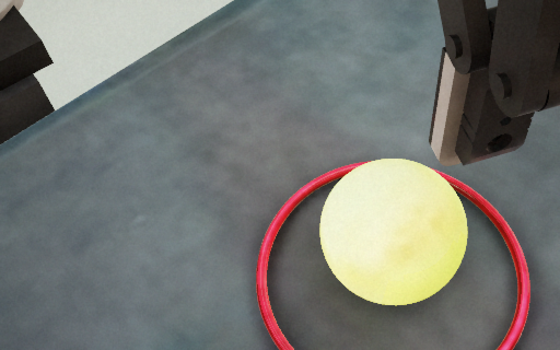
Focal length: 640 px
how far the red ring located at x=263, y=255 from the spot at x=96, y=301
8.7 cm
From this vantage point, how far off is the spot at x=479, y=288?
30.7 cm
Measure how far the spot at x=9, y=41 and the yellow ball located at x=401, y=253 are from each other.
29.9 cm
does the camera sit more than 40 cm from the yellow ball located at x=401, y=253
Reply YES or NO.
NO
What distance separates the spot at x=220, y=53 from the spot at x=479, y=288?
22.0 cm
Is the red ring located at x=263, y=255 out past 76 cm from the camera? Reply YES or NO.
NO
